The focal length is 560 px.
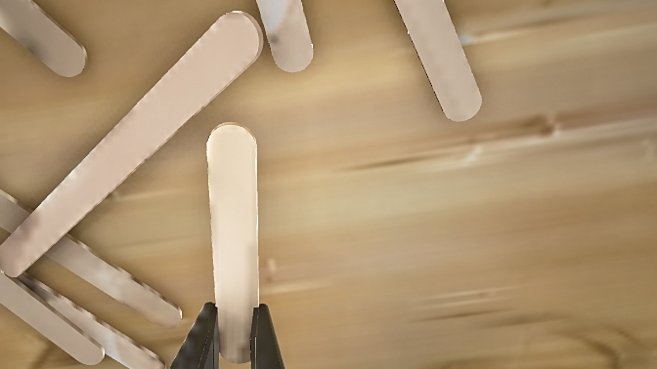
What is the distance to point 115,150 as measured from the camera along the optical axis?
12.3 centimetres

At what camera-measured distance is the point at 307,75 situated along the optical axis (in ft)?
0.47

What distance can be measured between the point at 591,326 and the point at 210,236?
0.13 metres

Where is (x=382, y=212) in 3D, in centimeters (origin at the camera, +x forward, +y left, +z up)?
(16.3, -1.5, -0.8)

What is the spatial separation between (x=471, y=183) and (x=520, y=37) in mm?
40

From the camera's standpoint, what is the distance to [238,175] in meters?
0.11

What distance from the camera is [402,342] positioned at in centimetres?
18.8

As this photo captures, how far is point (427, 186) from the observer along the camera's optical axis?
16.0 centimetres

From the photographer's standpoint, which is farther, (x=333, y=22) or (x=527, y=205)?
(x=527, y=205)

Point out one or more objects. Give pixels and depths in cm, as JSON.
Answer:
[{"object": "popsicle stick", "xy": [240, 163], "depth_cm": 11.1}]

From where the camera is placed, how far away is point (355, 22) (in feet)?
0.45

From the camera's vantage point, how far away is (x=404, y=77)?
14.5 centimetres

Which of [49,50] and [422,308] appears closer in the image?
[49,50]

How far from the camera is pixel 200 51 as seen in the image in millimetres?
106

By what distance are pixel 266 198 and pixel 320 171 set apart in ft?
0.06

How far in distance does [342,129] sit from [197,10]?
4.7cm

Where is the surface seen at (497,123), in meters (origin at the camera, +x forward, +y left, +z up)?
(0.153, -0.044, 0.016)

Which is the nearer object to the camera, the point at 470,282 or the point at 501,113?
the point at 501,113
